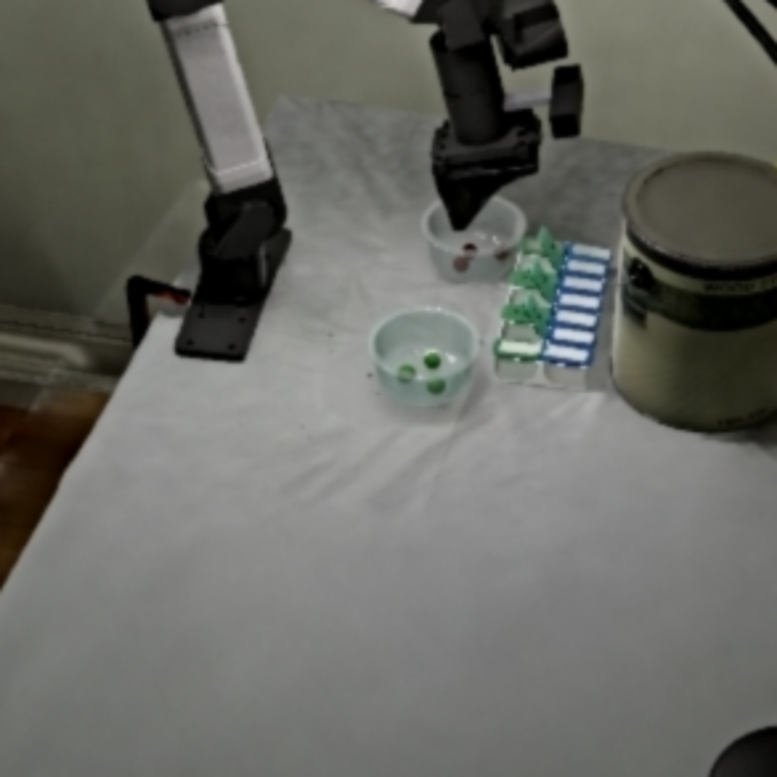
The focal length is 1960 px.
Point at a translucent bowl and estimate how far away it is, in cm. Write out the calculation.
Location: (412, 343)
Endpoints: (377, 371), (479, 337)
Size in the image = sqrt((479 - 377)^2 + (371 - 337)^2) = 108 px
Physical size ≈ 10.2 cm
Depth = focal length * physical size / size in the image = 1960 * 10.2 / 108 = 185.1 cm
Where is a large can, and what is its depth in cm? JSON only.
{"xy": [680, 346], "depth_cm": 171.6}
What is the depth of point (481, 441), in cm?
175.3
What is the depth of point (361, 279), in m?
1.933
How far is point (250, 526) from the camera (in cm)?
166.1
